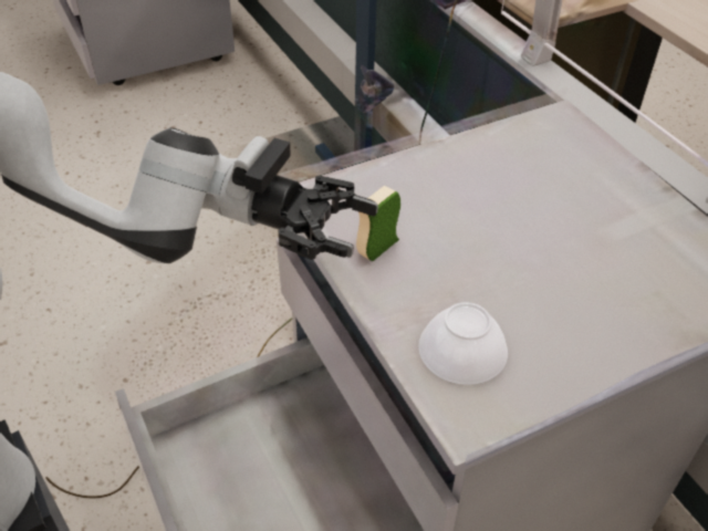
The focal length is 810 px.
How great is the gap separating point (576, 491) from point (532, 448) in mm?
268

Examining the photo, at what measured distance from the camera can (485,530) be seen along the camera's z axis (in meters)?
1.250

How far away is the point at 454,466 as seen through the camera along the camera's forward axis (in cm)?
104.0

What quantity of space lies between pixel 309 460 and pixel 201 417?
0.791ft

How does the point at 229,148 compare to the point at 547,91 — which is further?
the point at 229,148

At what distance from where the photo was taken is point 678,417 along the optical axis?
4.345 ft

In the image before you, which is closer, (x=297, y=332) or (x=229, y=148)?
(x=297, y=332)

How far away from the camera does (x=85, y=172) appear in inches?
109.93

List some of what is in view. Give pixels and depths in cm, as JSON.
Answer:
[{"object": "sponge", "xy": [385, 221], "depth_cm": 125.8}]

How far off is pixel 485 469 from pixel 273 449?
1.970ft

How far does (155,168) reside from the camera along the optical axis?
107.1 cm

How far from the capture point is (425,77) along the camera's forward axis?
7.412ft

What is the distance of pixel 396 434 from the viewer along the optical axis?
1216 mm

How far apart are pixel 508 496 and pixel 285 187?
0.560m

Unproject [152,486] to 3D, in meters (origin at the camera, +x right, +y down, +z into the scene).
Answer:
(-0.354, 0.387, 1.417)

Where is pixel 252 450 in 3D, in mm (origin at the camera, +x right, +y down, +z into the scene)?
(-198, 363, 1583)

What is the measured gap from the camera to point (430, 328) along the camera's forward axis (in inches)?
45.15

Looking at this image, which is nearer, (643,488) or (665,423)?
(665,423)
